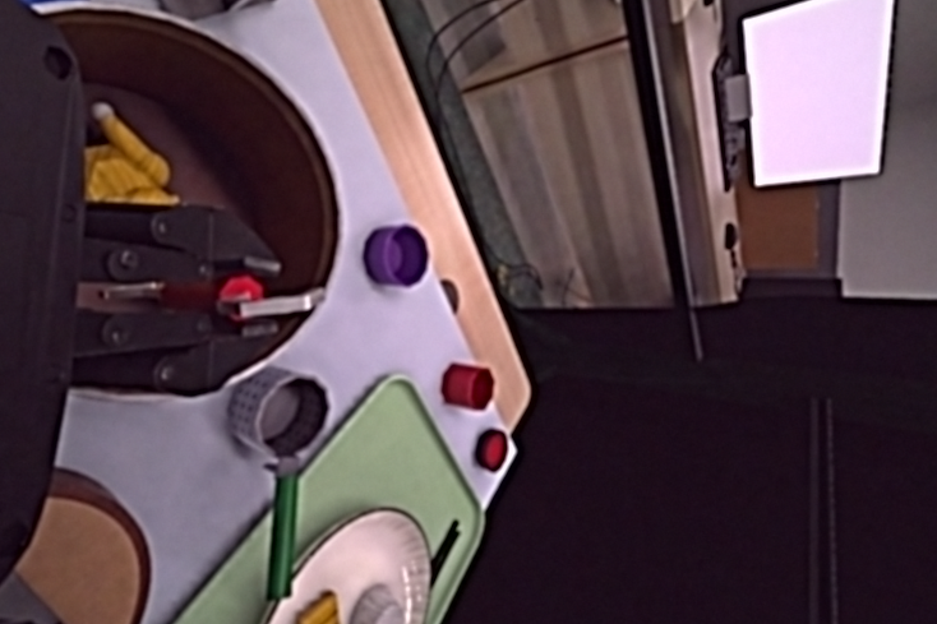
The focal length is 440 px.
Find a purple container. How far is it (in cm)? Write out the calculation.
Pixel: (406, 264)
Edges: (362, 255), (428, 255)
Apparent size = 428 - 362 = 66 px
Real size ≈ 6.5 cm
Distance = focal length * real size / apparent size = 440 * 6.5 / 66 = 43.3 cm
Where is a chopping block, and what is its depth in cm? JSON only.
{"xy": [111, 563], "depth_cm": 22.9}
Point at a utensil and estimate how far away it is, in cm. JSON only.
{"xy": [220, 296], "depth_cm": 14.0}
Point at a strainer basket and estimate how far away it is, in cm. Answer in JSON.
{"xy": [258, 411], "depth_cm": 28.4}
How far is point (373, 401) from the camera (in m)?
0.41
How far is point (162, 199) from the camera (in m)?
0.24
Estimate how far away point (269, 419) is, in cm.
33.0
